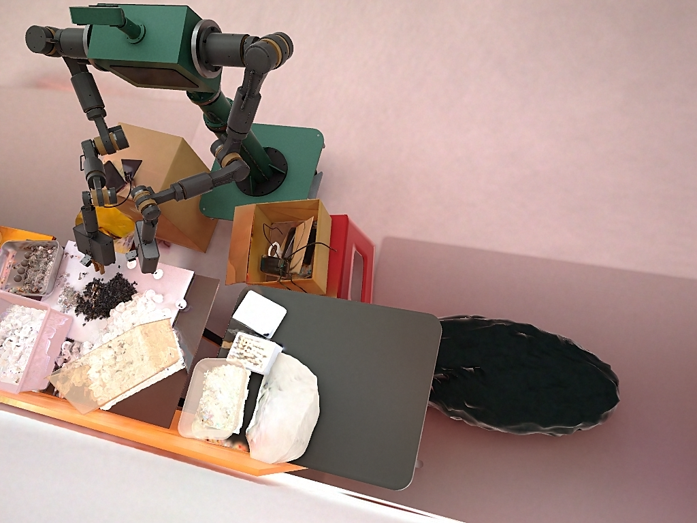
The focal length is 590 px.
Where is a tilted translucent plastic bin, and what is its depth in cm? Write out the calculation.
Location: (88, 393)
Edge pixels: (64, 396), (174, 335)
Size in pixels = sqrt((174 - 64)^2 + (396 - 335)^2) = 126 px
Actual size ≈ 34.6 cm
Distance from the camera = focal length * actual size / size in pixels = 590 * 34.6 / 126 = 162.0 cm
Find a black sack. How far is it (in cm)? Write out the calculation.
Location: (513, 374)
Edge pixels: (516, 434), (534, 325)
Size in pixels = sqrt((534 - 516)^2 + (434 - 325)^2) = 110 px
Actual size ≈ 39.0 cm
Distance from the camera = focal length * actual size / size in pixels = 590 * 39.0 / 110 = 209.2 cm
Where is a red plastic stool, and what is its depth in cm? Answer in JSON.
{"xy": [341, 263], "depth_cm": 219.6}
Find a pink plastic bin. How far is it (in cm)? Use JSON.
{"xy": [33, 370], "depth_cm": 179.8}
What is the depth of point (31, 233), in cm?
243.8
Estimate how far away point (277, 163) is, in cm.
262.3
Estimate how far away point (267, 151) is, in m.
2.66
